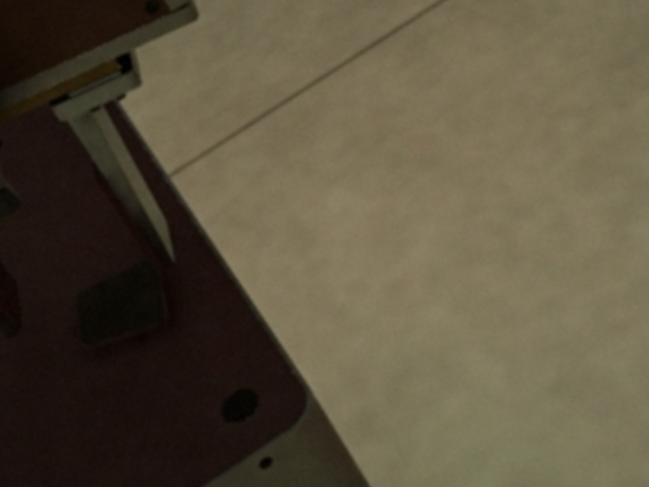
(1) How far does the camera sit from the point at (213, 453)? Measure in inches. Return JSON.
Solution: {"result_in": 17.8}
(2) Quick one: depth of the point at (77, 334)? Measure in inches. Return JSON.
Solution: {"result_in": 20.0}
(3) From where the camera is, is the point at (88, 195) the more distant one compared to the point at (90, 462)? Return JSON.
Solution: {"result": true}
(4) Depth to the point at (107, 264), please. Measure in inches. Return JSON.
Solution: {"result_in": 20.8}
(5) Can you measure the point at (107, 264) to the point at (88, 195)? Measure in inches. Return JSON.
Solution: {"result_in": 1.6}
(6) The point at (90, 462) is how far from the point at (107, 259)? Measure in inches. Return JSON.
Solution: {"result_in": 3.4}
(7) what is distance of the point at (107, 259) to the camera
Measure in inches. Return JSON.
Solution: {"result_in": 20.8}
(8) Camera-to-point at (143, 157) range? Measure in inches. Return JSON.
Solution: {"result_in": 22.1}
